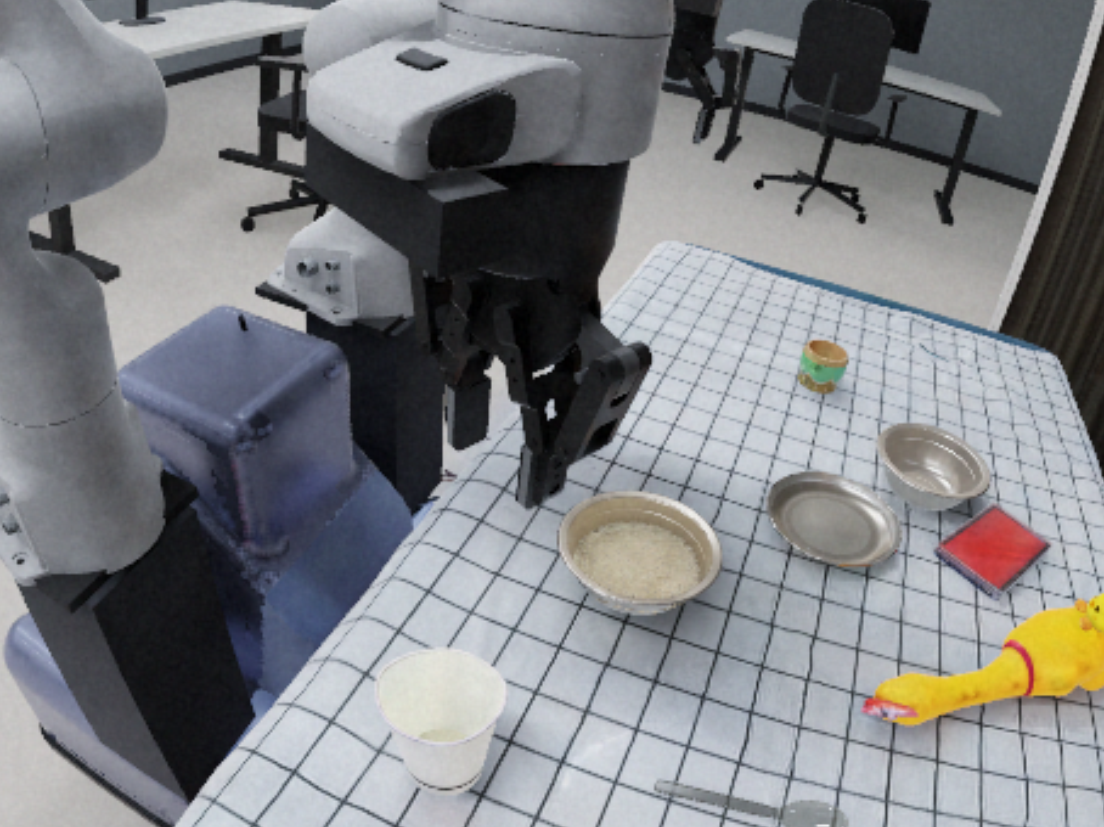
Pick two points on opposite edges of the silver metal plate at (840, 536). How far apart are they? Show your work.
Actual span ≈ 14.1 cm
Edge pixels: (766, 497), (900, 542)
Span in pixels = √((900 - 766)² + (542 - 497)²) = 141 px
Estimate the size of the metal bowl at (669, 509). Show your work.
Actual span ≈ 13.3 cm
Edge pixels: (559, 553), (722, 553)
Span in pixels = 722 - 559 = 163 px
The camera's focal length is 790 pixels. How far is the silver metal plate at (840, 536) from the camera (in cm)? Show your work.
Distance = focal length × actual span / span in pixels = 790 × 14.1 / 141 = 79.0 cm
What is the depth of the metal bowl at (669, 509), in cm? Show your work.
Distance = focal length × actual span / span in pixels = 790 × 13.3 / 163 = 64.5 cm
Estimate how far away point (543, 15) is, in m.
0.236
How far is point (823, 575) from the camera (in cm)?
68.9
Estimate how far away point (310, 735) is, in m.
0.444
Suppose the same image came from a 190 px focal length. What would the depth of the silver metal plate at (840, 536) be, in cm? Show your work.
Distance = focal length × actual span / span in pixels = 190 × 14.1 / 141 = 19.0 cm
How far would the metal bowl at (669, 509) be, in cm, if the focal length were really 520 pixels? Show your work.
Distance = focal length × actual span / span in pixels = 520 × 13.3 / 163 = 42.4 cm
